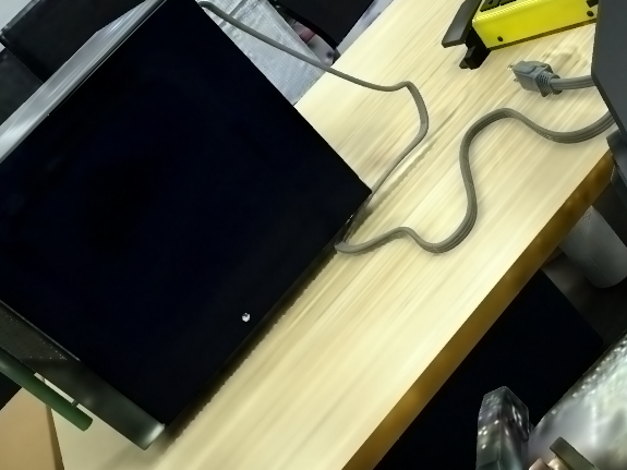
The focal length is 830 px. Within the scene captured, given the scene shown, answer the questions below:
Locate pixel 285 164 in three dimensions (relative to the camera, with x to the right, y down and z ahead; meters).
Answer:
(-0.024, -0.060, 0.708)

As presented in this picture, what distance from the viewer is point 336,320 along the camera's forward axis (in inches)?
26.01

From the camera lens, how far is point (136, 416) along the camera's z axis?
2.253 feet

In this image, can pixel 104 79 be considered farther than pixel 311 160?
No

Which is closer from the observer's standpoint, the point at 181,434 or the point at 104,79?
the point at 104,79

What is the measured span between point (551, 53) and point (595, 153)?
19.0 centimetres

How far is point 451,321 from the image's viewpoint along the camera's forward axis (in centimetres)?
54.8

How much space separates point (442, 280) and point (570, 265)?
1.44 metres

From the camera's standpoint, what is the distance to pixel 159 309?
2.232ft

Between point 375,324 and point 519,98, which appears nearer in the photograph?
point 375,324

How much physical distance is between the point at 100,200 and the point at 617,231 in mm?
1521

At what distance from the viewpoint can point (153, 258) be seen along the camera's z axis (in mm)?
673

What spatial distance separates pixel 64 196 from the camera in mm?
641

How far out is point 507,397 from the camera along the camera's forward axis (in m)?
0.43

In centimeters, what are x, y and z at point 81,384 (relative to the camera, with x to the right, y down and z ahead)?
(-18.4, 11.8, 66.6)

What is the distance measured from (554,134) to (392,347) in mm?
198

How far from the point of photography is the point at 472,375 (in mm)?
1570
